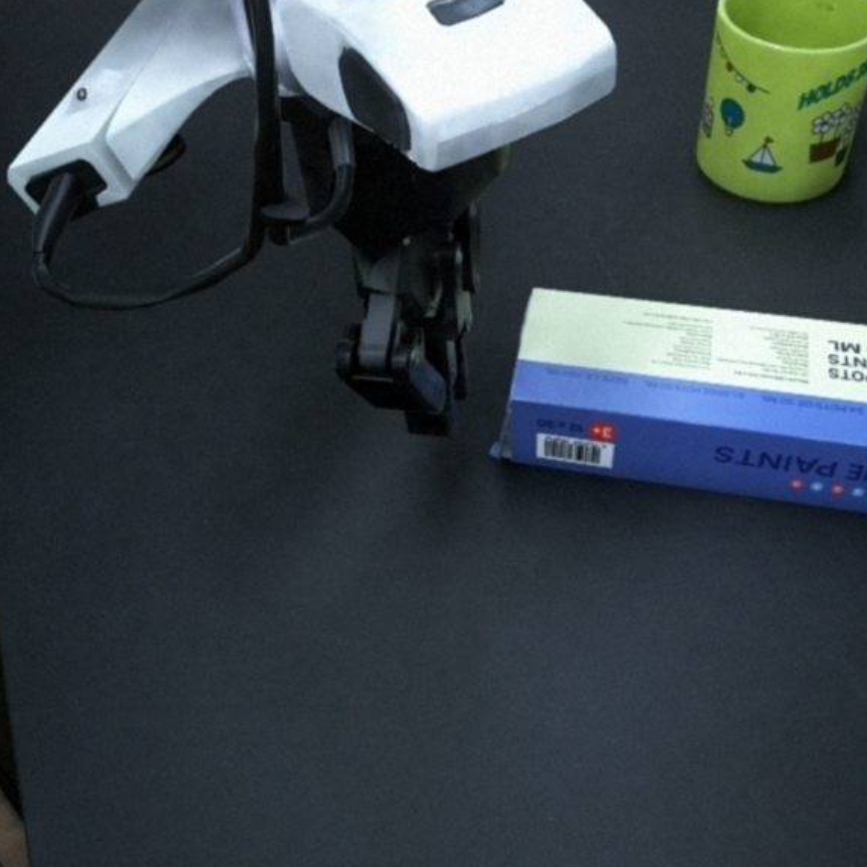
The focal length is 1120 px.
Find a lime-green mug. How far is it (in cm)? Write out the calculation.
Location: (788, 68)
Endpoints: (708, 75), (863, 98)
Size in the image = sqrt((863 - 708)**2 + (98 - 75)**2) = 157 px
Actual size ~ 8.2 cm
Depth = focal length * actual size / size in the image = 1120 * 8.2 / 157 = 58.5 cm
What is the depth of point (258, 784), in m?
0.40
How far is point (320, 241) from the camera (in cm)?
61.2
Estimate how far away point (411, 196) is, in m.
0.37
